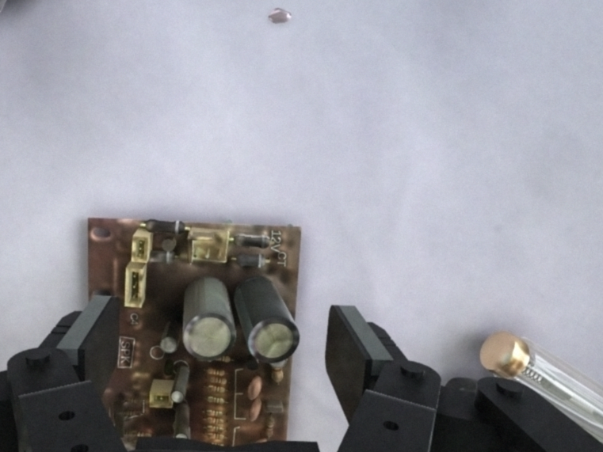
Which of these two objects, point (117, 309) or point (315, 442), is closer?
point (315, 442)

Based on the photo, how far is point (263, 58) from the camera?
168mm

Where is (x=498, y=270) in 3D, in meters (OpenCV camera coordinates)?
(0.073, 0.017, 0.199)

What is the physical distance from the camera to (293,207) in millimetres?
182

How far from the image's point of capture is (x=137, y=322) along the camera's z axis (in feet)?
0.59

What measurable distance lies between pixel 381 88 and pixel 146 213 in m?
0.10

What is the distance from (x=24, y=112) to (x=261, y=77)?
84mm

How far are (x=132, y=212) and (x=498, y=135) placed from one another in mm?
135

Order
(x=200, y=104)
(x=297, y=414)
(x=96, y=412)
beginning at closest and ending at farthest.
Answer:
1. (x=96, y=412)
2. (x=200, y=104)
3. (x=297, y=414)

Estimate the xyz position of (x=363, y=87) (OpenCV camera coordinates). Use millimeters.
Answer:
(21, -49, 175)

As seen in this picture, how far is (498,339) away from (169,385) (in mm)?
123

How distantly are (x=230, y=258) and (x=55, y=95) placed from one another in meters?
0.08

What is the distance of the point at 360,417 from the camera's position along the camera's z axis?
3.34 inches

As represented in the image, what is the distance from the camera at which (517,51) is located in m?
0.18

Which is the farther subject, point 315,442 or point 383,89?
point 383,89

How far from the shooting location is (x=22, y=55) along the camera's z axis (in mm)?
155

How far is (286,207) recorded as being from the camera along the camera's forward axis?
7.14 inches

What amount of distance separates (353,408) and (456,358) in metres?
0.09

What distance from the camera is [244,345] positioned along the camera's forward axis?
0.615 ft

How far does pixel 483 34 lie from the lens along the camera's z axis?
177 millimetres

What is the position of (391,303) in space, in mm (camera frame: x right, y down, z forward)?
(33, 30, 196)

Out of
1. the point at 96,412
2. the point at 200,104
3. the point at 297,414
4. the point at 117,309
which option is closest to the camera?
the point at 96,412
